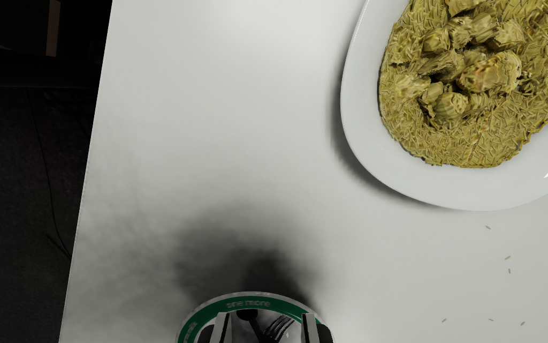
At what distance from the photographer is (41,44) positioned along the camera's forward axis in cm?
51.0

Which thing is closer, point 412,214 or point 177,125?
point 177,125

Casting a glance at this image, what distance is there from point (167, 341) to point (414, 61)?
1.352ft

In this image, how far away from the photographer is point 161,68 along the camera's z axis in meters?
0.199

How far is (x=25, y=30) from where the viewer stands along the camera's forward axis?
1.646ft

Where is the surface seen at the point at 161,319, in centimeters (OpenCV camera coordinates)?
(-14.1, 18.4, 29.2)

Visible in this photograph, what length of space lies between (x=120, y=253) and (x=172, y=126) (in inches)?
6.36

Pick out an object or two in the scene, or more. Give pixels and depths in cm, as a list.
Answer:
- white oval bowl (500, 184): 19.3 cm

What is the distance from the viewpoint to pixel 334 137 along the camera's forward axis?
0.215 m

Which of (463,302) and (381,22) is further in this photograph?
(463,302)

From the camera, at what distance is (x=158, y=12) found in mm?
186

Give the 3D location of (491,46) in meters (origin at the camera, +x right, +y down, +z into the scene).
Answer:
(0.164, -0.094, 0.177)

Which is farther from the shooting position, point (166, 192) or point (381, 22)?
point (166, 192)

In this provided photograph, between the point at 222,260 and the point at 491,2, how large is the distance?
0.321m

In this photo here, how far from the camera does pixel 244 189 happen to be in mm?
234

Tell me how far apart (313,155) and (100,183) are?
0.213 metres

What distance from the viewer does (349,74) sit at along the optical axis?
161 mm

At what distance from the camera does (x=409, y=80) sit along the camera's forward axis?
0.179 metres
